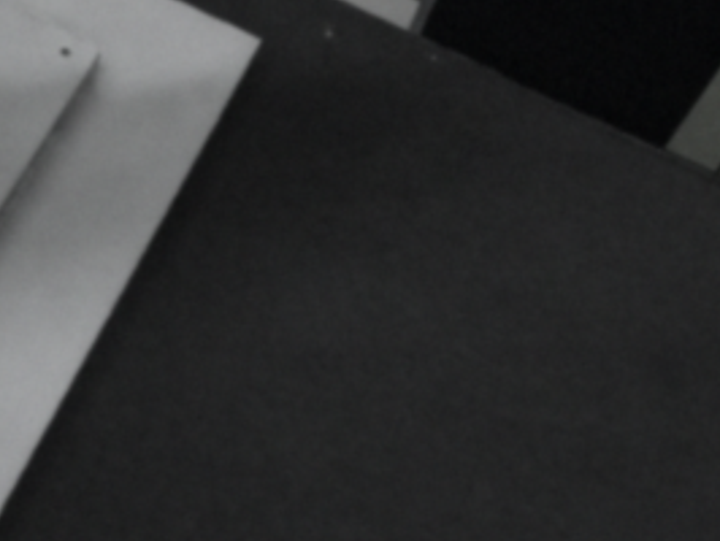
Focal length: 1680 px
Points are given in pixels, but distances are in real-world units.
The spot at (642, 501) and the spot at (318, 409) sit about 11.9 cm from each other.
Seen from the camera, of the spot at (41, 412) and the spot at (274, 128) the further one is the spot at (274, 128).
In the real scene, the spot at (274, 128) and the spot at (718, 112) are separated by 102.2 cm, point to point.
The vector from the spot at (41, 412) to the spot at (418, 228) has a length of 16.9 cm.
